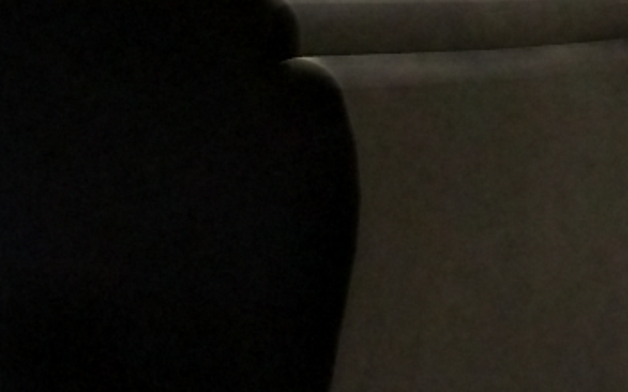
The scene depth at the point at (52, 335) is 20 in.
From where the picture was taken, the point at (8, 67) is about 20 in away.
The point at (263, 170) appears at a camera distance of 20 in.
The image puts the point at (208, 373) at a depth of 20 in.
